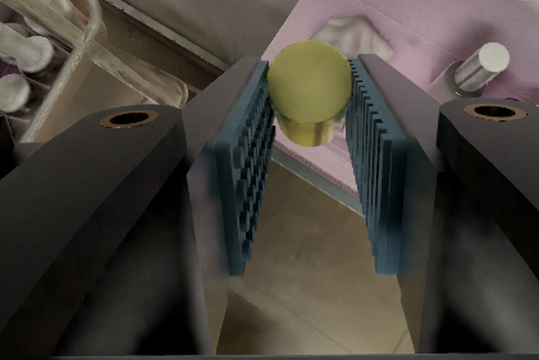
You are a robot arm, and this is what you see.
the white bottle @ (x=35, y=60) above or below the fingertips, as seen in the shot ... Above.
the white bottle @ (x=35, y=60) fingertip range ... 13 in.
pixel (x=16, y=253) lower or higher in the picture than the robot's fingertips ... Lower.
